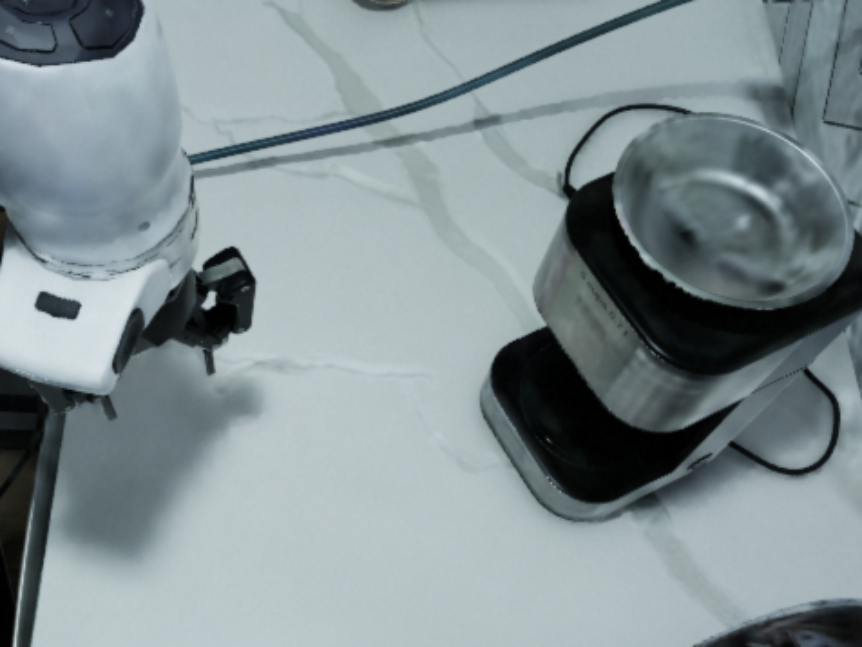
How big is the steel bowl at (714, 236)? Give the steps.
Actual size ≈ 13.5 cm
Opposite edges: (614, 194), (854, 228)
Size in the image = √((854 − 614)² + (228 − 194)²) = 242 px
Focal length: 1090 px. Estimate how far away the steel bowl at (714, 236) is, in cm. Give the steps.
Distance = focal length × actual size ÷ size in the image = 1090 × 13.5 ÷ 242 = 60.8 cm
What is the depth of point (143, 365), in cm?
85.2
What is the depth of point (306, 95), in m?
0.999
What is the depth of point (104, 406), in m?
0.676
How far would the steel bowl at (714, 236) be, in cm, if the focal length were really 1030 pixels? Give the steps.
Distance = focal length × actual size ÷ size in the image = 1030 × 13.5 ÷ 242 = 57.5 cm
